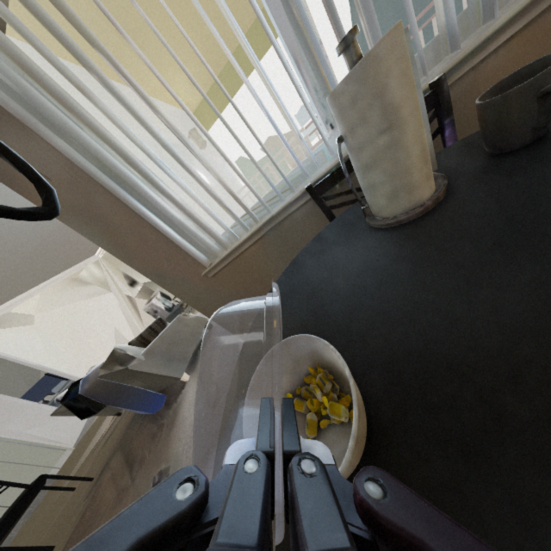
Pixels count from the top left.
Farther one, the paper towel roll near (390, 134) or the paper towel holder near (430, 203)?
paper towel holder
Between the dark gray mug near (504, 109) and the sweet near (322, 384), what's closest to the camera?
sweet
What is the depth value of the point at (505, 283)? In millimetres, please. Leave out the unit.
205
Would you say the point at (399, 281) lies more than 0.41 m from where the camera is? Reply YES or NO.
NO
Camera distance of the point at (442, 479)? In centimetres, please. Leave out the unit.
14.8
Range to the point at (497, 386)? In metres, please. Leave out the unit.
0.161
